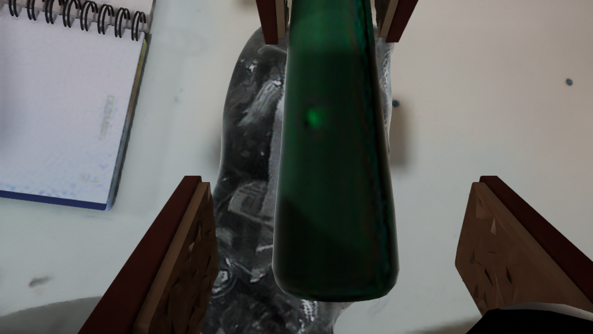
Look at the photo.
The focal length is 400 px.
Q: in the gripper's frame, how should the end effector translate to align with the point at (422,231) in metres? Return JSON. Positive means left and up.
=> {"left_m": -0.107, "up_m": -0.164}
Check the distance from my fingertips to the point at (155,95). Use metres. Return JSON.
=> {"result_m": 0.297}
From the wrist camera view, how far is the point at (394,164) from the fingertips in metres? Return JSON.
=> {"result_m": 0.298}
find the forward offset of the point at (422,231) from the fingertips along the gripper's pointing direction
Use metres. Return JSON.
=> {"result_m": 0.229}
